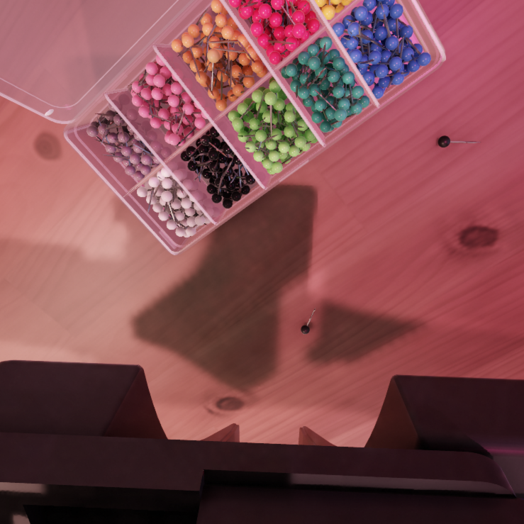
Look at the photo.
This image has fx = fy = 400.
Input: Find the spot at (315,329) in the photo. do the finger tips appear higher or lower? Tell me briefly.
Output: The finger tips are lower in the photo.
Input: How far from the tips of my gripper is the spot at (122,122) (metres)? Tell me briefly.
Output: roughly 0.133 m
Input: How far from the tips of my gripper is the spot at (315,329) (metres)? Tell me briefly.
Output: roughly 0.063 m
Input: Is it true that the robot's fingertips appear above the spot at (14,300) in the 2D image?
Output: no
